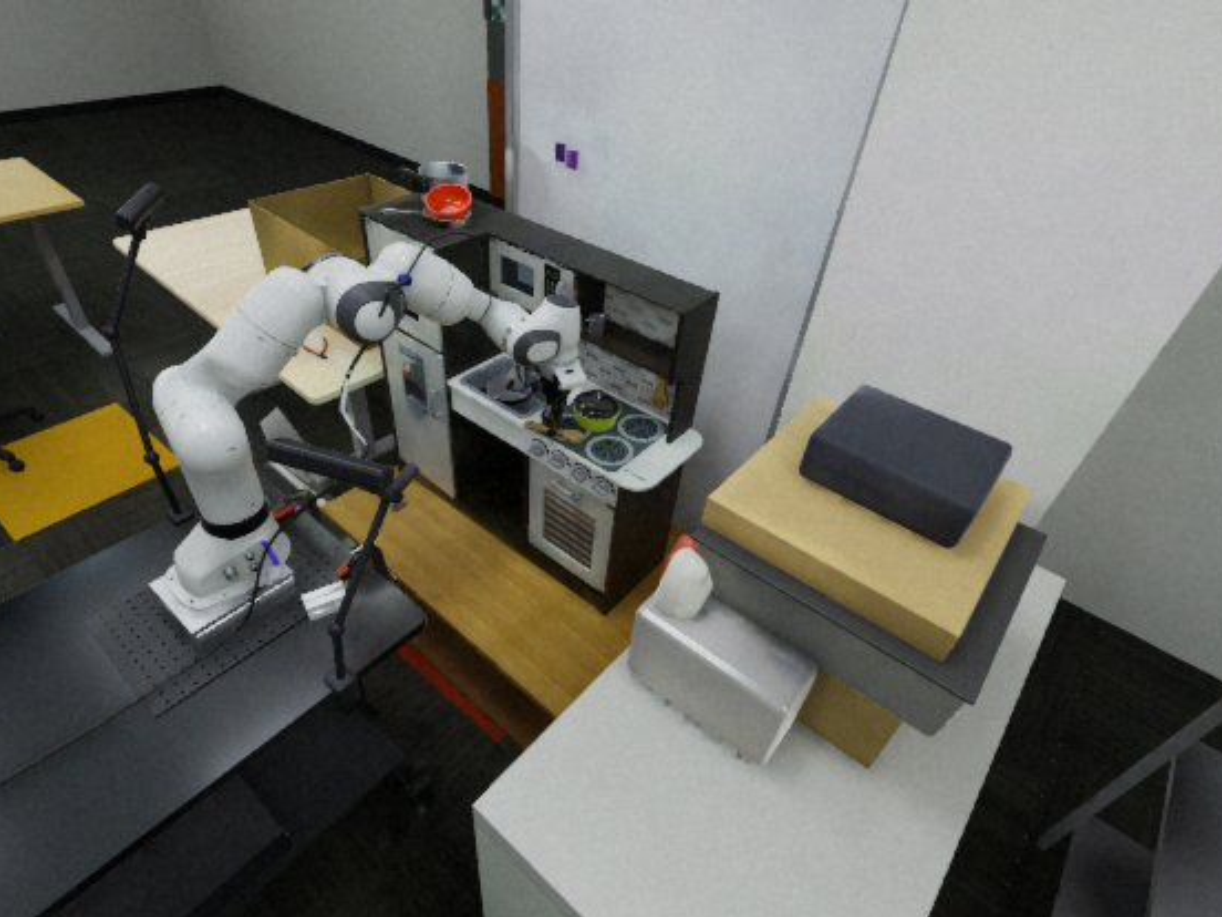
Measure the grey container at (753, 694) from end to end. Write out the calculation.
Real span ~ 22.1 cm
Opposite edges: (635, 613), (794, 719)
Apparent span = sqrt((794 - 635)**2 + (719 - 613)**2) = 191 px
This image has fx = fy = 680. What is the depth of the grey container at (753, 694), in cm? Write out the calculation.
Depth = focal length * real span / apparent span = 680 * 22.1 / 191 = 78.7 cm
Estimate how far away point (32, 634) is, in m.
1.296
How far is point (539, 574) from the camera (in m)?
2.007
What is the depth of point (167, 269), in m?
2.557
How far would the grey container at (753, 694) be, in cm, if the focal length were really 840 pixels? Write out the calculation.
Depth = focal length * real span / apparent span = 840 * 22.1 / 191 = 97.2 cm
